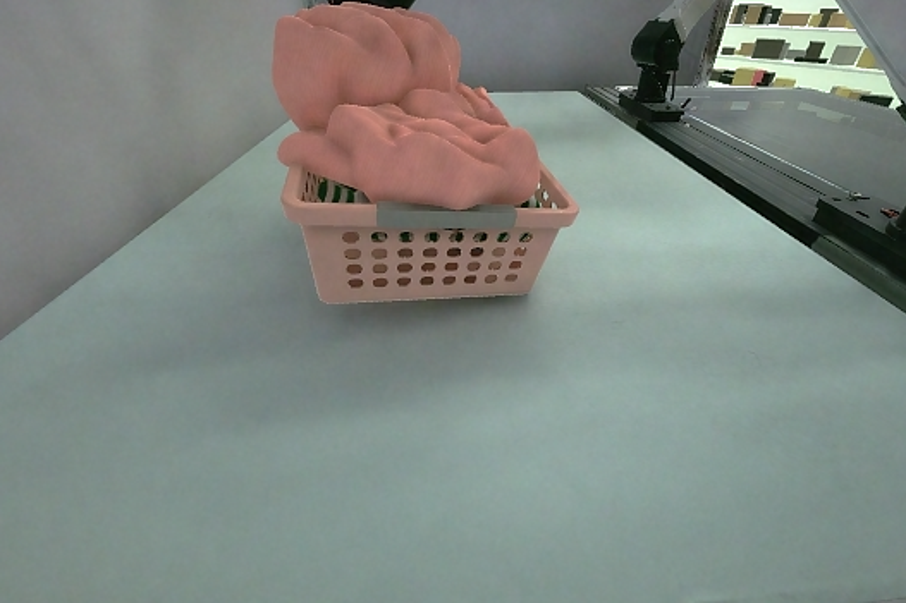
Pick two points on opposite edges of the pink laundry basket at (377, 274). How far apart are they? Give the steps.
Actual size ≈ 17.4 cm
Edges: (303, 232), (558, 232)
Size in pixels = 558 − 303 = 255 px
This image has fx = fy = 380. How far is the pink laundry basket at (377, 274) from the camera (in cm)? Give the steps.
Depth = focal length × actual size / size in pixels = 380 × 17.4 / 255 = 25.9 cm
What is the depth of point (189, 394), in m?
0.247
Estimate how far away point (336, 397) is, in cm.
24.6
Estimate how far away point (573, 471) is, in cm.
20.8
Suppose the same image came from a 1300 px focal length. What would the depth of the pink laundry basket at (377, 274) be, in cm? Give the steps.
Depth = focal length × actual size / size in pixels = 1300 × 17.4 / 255 = 88.7 cm
